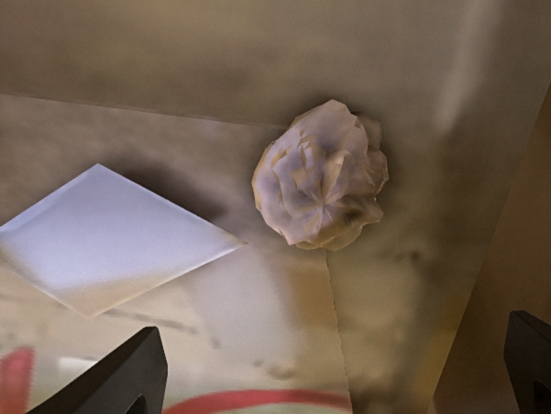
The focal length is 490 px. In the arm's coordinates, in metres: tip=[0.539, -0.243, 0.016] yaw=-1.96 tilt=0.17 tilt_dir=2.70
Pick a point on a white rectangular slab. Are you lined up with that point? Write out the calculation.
White rectangular slab: pixel (134, 234)
Spot straight below the gripper: (321, 153)
Offset right in the picture ≈ -0.072 m
Offset up in the picture ≈ -0.024 m
Picture right, in the arm's axes = (cos(yaw), sin(yaw)) = (cos(-1.96), sin(-1.96)) = (-0.379, -0.925)
Picture up, in the arm's axes = (-sin(yaw), cos(yaw)) = (0.925, -0.379)
Move = offset right · picture right + offset up · picture up = -0.072 · (-0.379, -0.925) + (-0.024) · (0.925, -0.379) = (0.005, 0.076) m
New position = tip + move = (0.539, -0.243) + (0.005, 0.076) = (0.544, -0.167) m
Length of the move = √(0.005² + 0.076²) = 0.076 m
Lined up (within 0.02 m)? 0.076 ≥ 0.02, so no
